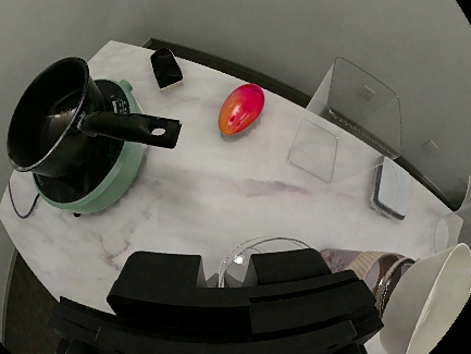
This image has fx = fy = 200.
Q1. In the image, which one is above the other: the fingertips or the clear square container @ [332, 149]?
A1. The clear square container @ [332, 149].

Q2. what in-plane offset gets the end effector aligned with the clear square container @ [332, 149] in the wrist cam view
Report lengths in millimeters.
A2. Right by 146 mm / up by 77 mm.

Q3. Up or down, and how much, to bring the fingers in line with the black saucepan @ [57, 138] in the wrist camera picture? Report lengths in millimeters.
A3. Up by 86 mm.

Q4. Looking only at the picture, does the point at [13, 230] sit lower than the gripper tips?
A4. No.

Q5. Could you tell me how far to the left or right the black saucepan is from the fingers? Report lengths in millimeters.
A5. Left by 306 mm.

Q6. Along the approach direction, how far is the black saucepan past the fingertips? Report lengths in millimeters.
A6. 177 mm.

